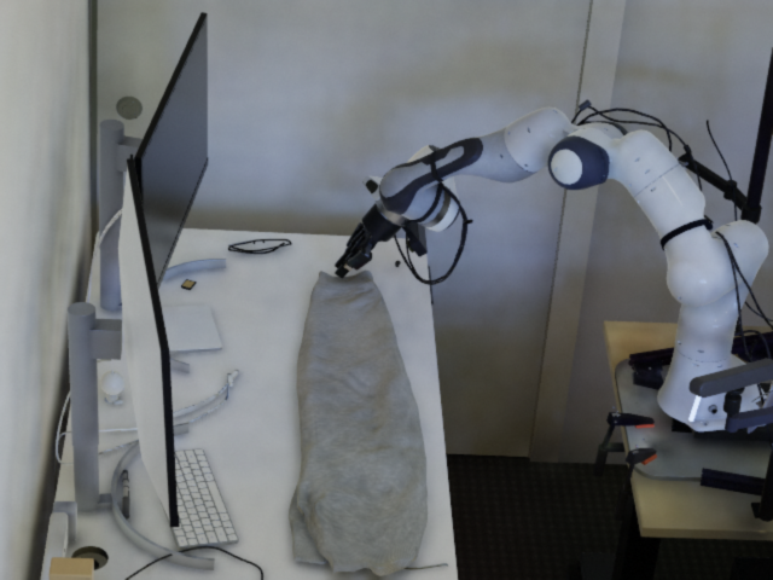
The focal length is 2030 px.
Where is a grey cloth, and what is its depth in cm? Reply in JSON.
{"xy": [366, 457], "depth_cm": 379.9}
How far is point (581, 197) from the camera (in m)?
4.73
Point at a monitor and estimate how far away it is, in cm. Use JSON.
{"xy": [160, 442], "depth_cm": 330.7}
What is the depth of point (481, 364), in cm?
499.4
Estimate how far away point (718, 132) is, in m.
4.65
